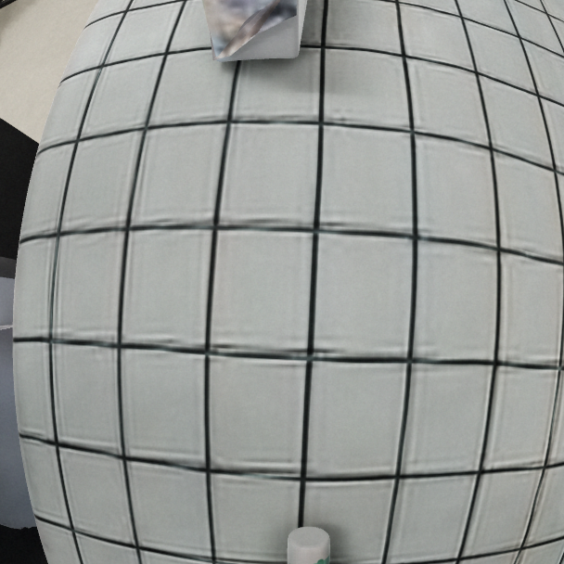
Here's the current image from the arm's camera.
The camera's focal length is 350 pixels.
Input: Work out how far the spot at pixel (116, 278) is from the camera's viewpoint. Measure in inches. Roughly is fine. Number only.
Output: 5
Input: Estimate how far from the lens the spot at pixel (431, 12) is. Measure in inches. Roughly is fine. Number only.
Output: 6
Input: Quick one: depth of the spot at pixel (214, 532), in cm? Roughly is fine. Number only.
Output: 11
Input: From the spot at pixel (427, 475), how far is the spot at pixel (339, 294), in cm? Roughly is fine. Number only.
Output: 8
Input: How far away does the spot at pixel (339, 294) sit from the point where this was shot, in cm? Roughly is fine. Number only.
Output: 12
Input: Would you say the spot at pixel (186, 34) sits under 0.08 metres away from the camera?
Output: Nope.
